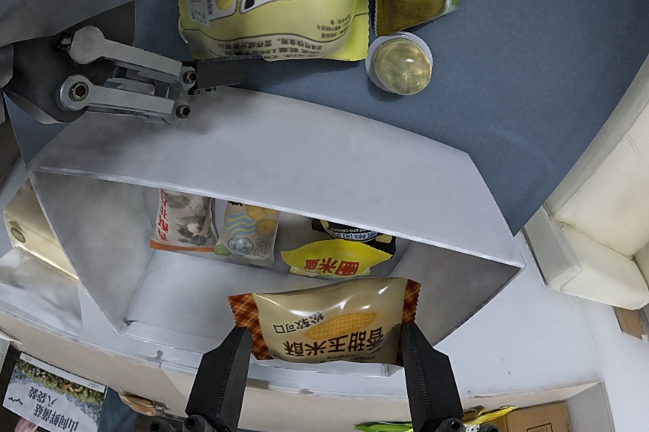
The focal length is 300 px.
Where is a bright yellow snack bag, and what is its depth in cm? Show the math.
Pixel: (352, 253)
Endpoints: (281, 256), (384, 260)
Apparent span = sqrt((384 - 281)^2 + (260 - 256)^2) = 103 px
Physical span ≈ 9.3 cm
Depth = focal length * physical span / apparent span = 300 * 9.3 / 103 = 27.1 cm
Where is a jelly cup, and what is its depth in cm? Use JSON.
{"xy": [411, 70], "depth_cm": 15.1}
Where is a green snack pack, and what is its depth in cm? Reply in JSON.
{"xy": [371, 427], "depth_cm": 53.2}
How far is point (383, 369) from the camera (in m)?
0.31
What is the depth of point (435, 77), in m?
0.18
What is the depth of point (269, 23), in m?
0.10
